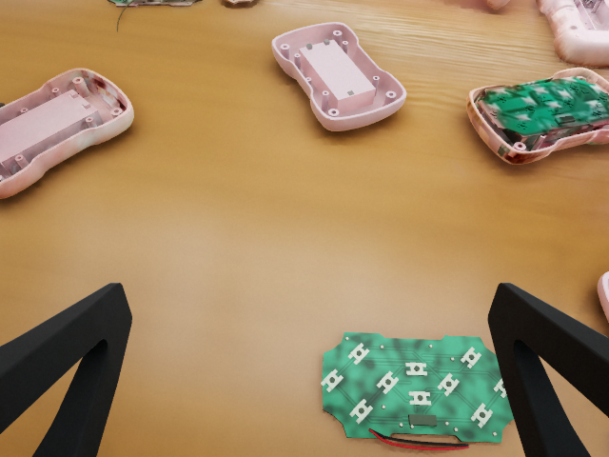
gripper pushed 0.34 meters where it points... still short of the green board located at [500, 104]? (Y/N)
N
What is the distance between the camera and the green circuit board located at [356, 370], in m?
0.17 meters
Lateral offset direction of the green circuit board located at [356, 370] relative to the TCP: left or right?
right
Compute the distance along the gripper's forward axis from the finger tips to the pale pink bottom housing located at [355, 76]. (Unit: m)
0.17 meters
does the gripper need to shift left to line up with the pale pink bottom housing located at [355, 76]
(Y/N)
N
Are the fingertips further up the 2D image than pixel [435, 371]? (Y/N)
Y
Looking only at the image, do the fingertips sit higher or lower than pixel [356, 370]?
higher
